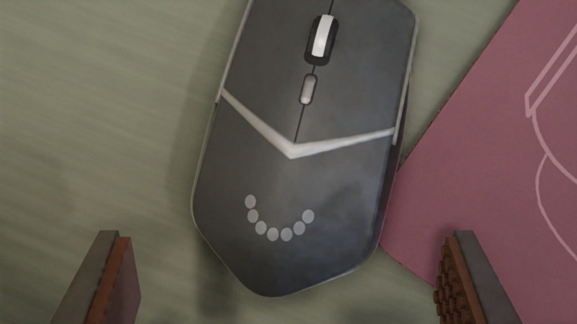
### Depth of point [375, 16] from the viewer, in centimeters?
18.9 cm

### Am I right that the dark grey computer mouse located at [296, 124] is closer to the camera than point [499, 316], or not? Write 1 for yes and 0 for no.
0

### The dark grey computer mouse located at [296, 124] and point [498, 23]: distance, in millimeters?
78 mm

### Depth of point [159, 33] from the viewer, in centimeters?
21.9 cm

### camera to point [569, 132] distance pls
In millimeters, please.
198 mm

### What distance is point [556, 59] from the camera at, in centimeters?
19.8 cm

